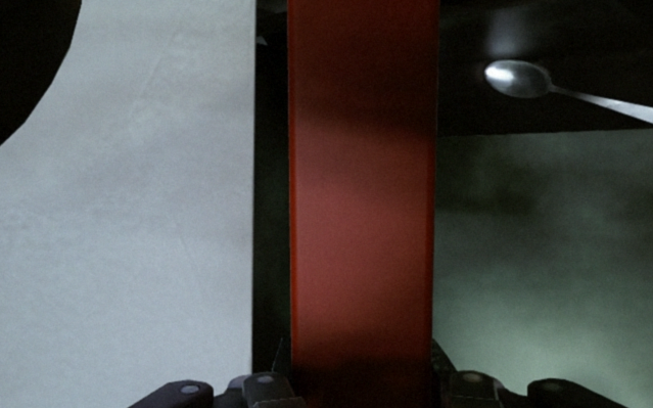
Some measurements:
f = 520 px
Depth ordering question: the spoon at pixel x=524, y=83 in front of pixel x=92, y=331 relative to the camera?
a) No
b) Yes
a
Find which of pixel x=79, y=193 and pixel x=4, y=107 lies farther from the camera.
a) pixel x=79, y=193
b) pixel x=4, y=107
a
Give the depth of pixel x=460, y=199 relative to the camera.
a) 68 cm
b) 41 cm
c) 25 cm
b
